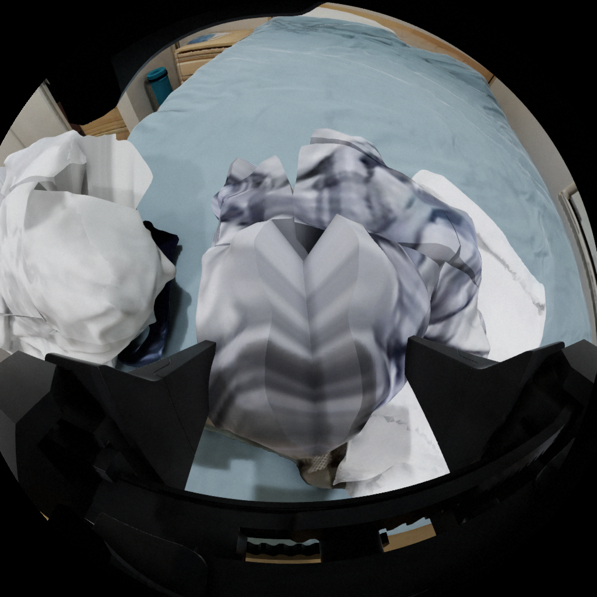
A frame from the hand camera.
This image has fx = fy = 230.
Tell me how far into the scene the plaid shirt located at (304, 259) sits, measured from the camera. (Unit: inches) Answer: 5.4 inches.
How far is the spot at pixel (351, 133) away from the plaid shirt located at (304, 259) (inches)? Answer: 13.2 inches.
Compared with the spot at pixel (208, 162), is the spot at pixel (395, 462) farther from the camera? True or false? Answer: False.
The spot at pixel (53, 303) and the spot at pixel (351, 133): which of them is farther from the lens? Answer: The spot at pixel (351, 133).
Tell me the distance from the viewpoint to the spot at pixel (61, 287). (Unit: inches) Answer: 3.3 inches.
